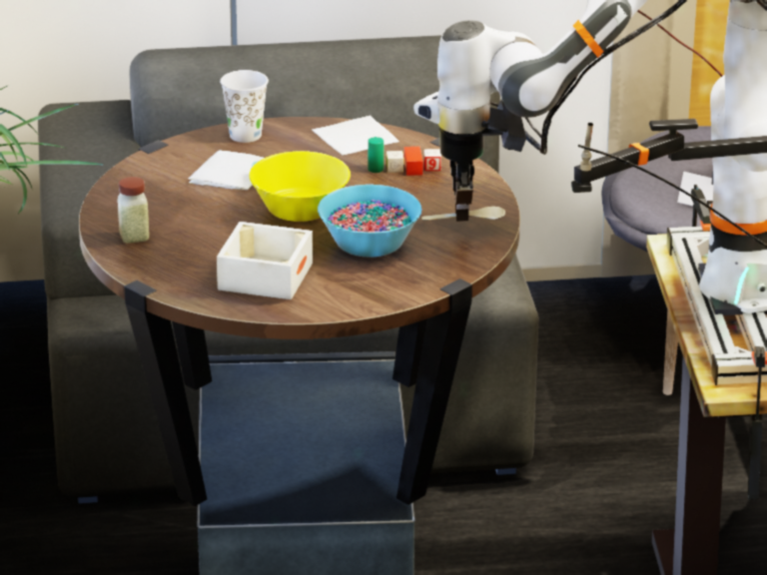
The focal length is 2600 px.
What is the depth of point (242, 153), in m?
4.74
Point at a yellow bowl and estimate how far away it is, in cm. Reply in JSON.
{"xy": [300, 186], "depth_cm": 462.7}
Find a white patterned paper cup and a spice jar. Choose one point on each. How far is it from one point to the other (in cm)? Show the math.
White patterned paper cup: at (243, 113), depth ≈ 476.8 cm
Spice jar: at (129, 213), depth ≈ 443.5 cm
Gap in the image plane ≈ 26.1 cm
Depth gap = 476.8 - 443.5 = 33.3 cm
Total distance = sqrt(gap in the image plane^2 + depth gap^2) = sqrt(26.1^2 + 33.3^2) = 42.3 cm
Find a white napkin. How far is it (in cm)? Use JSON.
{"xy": [222, 176], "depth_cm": 466.3}
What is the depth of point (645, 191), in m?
5.66
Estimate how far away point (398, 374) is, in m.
4.96
